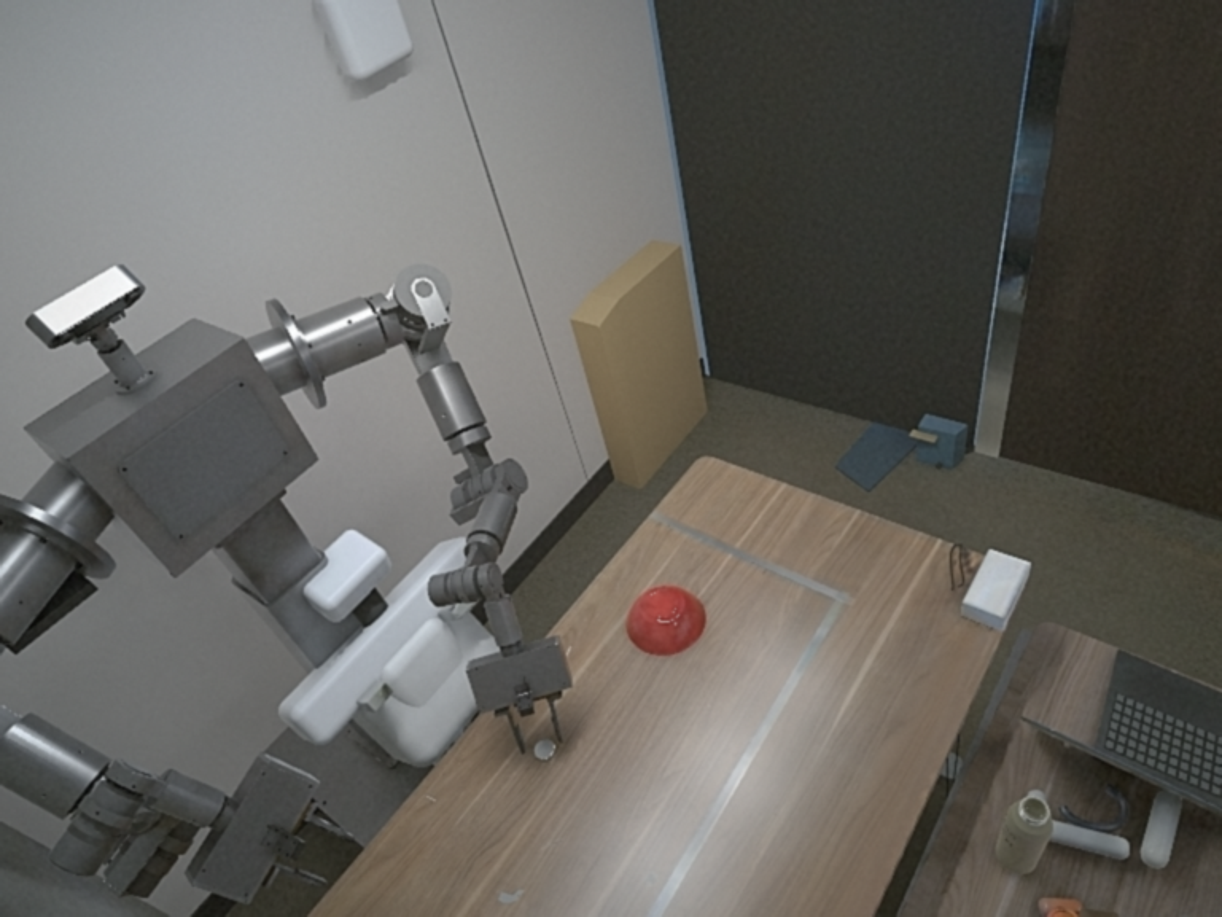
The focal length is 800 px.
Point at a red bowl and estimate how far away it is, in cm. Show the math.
Position in the image: (675, 621)
Edges: (639, 647), (692, 594)
Size in the image = √((692 − 639)² + (647 − 594)²) = 75 px
Actual size ≈ 14.7 cm
Depth = focal length × actual size / size in the image = 800 × 14.7 / 75 = 156.8 cm
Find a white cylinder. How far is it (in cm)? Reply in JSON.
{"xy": [1074, 836], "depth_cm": 122.9}
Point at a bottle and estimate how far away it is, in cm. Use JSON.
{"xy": [1038, 828], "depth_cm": 115.4}
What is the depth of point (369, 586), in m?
1.666
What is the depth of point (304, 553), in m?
1.601
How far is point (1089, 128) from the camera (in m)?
2.016
